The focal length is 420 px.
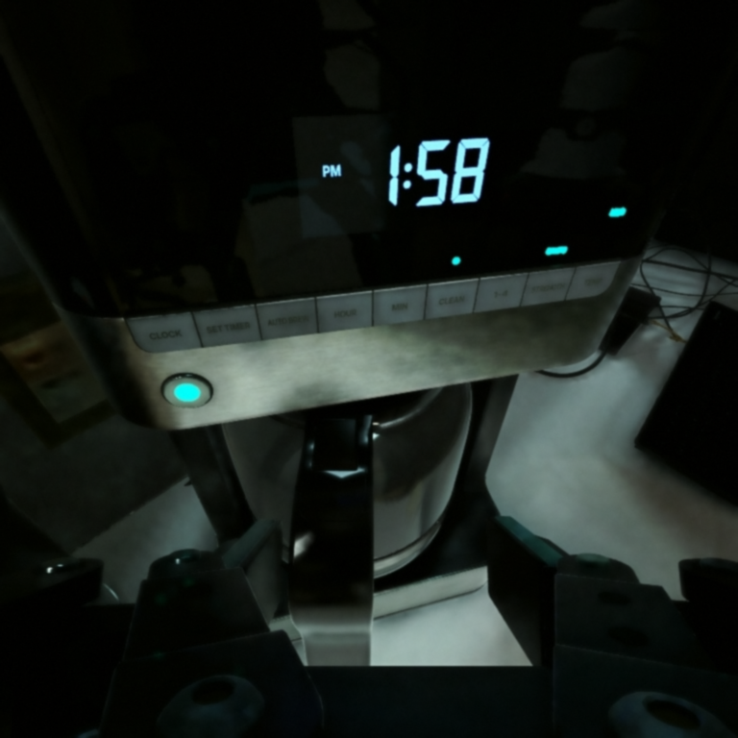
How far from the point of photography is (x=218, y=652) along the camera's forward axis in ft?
0.098

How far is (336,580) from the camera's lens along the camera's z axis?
0.451ft

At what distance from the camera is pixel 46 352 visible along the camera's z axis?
27.5 centimetres

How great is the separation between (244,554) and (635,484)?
58.8cm

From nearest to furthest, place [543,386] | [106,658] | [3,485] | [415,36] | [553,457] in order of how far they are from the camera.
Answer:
1. [106,658]
2. [415,36]
3. [3,485]
4. [553,457]
5. [543,386]

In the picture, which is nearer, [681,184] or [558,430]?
[558,430]

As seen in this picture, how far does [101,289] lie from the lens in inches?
3.98

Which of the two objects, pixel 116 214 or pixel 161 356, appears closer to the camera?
pixel 116 214

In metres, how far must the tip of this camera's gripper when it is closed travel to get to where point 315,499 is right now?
0.036

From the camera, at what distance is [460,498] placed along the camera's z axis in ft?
1.050

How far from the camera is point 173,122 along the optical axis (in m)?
0.082

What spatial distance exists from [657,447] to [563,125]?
572mm

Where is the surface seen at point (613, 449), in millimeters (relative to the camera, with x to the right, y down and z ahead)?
(338, 111, 574)

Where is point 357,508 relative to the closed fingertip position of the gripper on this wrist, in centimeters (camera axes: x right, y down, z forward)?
(-0.8, -0.4, 2.5)

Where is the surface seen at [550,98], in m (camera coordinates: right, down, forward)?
(0.042, -0.062, 0.096)

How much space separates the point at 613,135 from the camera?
4.13 inches

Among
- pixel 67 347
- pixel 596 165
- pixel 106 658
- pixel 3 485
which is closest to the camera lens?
pixel 106 658

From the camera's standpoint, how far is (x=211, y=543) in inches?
13.44

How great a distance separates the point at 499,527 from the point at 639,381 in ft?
2.298

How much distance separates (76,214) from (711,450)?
696 mm

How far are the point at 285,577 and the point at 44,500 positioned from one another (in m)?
0.245

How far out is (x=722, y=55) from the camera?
0.099 meters

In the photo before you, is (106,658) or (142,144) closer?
(106,658)

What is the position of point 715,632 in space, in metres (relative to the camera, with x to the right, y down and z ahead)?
(0.051, 0.039, 0.062)

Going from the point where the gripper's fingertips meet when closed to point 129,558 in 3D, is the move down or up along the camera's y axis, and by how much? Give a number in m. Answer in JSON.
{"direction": "down", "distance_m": 0.099}

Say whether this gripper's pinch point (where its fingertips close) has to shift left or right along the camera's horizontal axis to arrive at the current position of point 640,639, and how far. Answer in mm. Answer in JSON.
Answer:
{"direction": "right", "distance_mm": 21}

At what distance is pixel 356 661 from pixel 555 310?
166 mm
